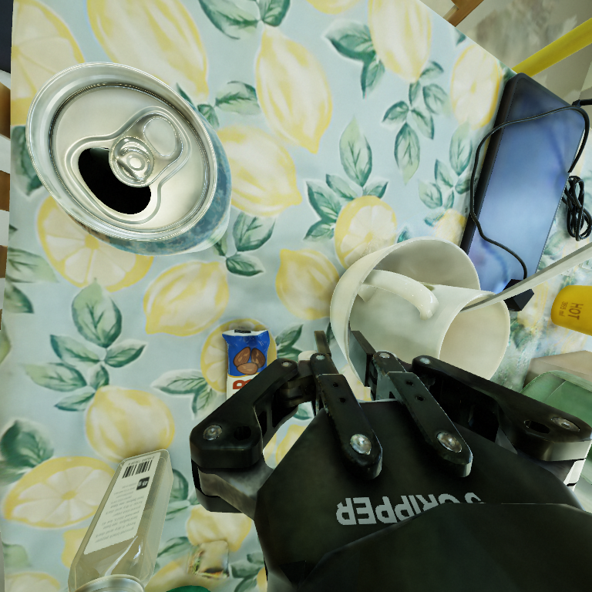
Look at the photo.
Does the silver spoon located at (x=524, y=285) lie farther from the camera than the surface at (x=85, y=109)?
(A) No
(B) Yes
B
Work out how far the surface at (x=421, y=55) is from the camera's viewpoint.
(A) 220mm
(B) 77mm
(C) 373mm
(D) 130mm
A
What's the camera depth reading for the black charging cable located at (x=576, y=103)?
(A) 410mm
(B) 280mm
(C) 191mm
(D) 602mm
B
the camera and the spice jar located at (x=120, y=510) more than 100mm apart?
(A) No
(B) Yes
B
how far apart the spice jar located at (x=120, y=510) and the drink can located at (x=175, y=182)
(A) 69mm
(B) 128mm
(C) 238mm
C
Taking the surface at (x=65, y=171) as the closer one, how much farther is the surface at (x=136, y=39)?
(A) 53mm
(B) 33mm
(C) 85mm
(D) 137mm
C
